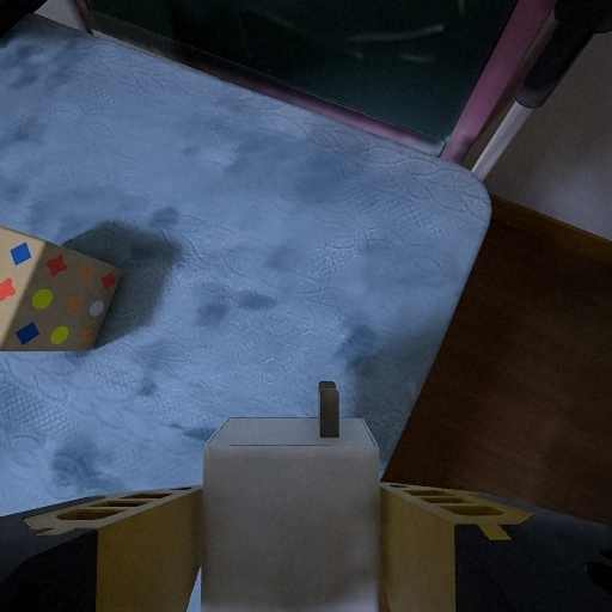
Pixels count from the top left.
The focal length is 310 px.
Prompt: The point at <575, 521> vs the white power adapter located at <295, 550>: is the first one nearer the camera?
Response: yes

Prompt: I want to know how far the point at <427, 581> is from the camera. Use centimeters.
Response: 6.2 centimetres

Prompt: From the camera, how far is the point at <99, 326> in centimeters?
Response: 19.6 centimetres

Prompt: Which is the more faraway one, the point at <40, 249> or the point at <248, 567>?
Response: the point at <40, 249>

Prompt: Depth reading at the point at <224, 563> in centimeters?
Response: 8.9 centimetres

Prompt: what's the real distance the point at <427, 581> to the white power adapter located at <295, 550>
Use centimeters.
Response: 4.1 centimetres

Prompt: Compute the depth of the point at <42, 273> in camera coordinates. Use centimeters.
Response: 15.0 centimetres

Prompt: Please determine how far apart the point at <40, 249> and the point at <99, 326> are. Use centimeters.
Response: 6.4 centimetres

